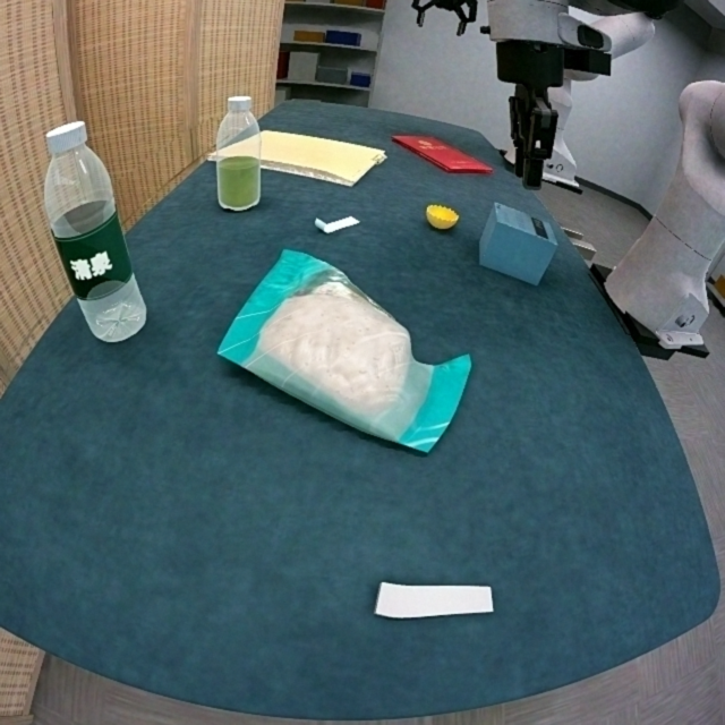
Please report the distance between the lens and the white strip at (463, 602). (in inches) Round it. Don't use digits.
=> eight inches
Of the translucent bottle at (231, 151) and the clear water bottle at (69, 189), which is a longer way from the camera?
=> the translucent bottle
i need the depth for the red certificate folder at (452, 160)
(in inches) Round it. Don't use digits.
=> thirty inches
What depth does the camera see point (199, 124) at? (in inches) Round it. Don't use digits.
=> forty-five inches
